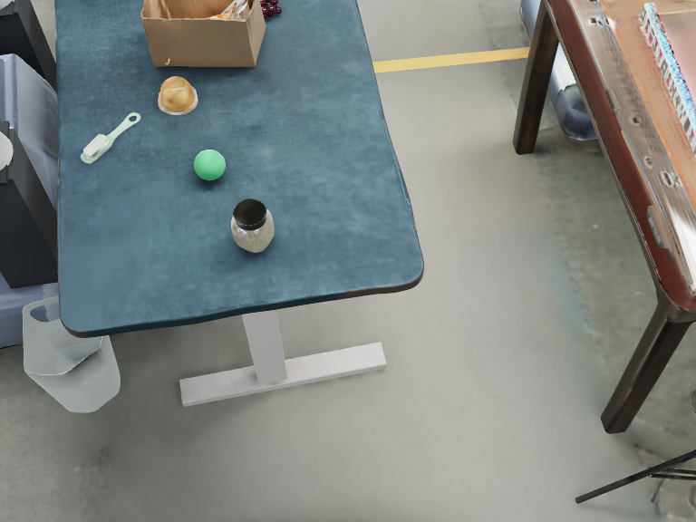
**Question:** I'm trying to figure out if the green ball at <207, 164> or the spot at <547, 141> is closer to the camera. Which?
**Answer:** Between the green ball at <207, 164> and the spot at <547, 141>, the one closer to the camera is the green ball at <207, 164>.

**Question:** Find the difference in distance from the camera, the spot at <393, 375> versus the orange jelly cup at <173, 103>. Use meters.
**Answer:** Depth-wise, the spot at <393, 375> exceeds the orange jelly cup at <173, 103> by 0.49m.

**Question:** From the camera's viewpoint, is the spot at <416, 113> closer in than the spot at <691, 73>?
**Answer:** no

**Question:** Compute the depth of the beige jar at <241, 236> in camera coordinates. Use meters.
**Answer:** The camera sees the beige jar at <241, 236> at a depth of 1.91m.

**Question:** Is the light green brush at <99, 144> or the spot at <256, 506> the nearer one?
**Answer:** Of the light green brush at <99, 144> and the spot at <256, 506>, nearest the camera position is the light green brush at <99, 144>.

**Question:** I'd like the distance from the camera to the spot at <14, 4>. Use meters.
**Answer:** The spot at <14, 4> sits 2.34m from the camera.

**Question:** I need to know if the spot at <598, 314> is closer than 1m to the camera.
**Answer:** no

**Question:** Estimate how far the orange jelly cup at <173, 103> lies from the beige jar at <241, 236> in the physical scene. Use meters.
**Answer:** The 3D distance between the beige jar at <241, 236> and the orange jelly cup at <173, 103> comes to 0.41m.

